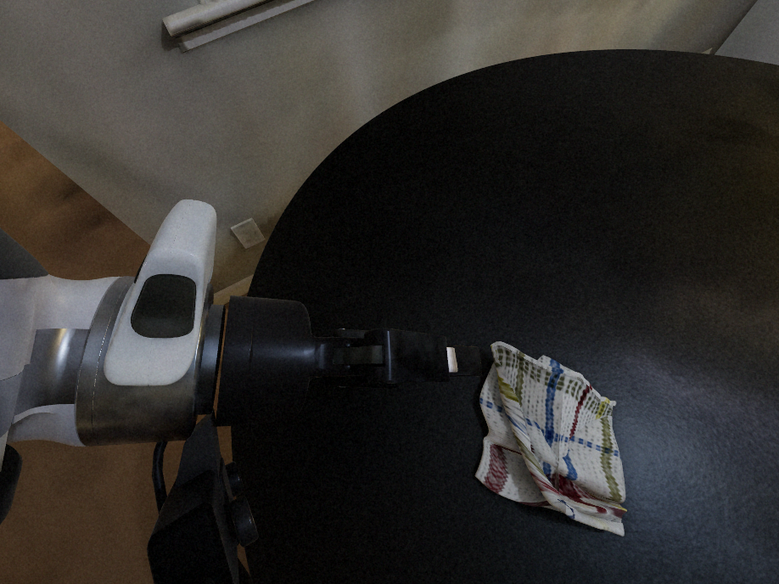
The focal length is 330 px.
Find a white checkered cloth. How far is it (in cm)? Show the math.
Location: (560, 427)
Edges: (536, 506), (579, 372)
Size in the image = sqrt((579 - 536)**2 + (506 - 372)**2) = 141 px
True size ~ 12.8 cm
Depth = focal length * true size / size in the image = 330 * 12.8 / 141 = 30.0 cm
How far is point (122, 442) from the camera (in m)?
0.161
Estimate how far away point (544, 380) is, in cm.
32.1
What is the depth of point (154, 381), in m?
0.147
